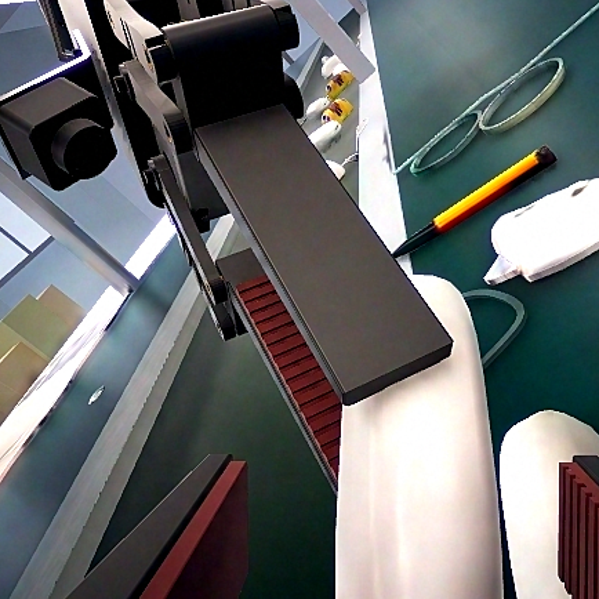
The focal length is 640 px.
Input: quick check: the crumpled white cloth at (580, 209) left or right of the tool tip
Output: Should be right.
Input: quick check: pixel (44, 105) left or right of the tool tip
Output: Should be left.
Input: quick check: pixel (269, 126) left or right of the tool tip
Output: Should be left.
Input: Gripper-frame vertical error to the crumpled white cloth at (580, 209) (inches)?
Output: Move the gripper 2.7in up.
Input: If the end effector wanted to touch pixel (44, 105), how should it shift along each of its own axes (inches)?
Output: Measured from the fingertips in gripper coordinates, pixel (44, 105) lies 4.0in left, 3.6in up and 2.6in forward.
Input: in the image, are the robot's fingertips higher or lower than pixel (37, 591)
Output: The robot's fingertips are higher in the image.
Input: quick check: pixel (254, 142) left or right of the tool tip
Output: Should be left.
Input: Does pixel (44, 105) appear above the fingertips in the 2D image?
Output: Yes.
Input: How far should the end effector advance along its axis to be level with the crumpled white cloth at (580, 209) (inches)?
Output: Roughly 8.0in.
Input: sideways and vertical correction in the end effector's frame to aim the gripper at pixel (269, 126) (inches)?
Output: Aligning the claw with pixel (269, 126) in the gripper frame takes 1.2in left and 3.1in up.
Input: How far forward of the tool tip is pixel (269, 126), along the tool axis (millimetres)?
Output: Estimated 31mm.
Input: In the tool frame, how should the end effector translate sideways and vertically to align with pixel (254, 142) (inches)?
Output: It's 1.3in left and 2.9in up in the gripper's frame.
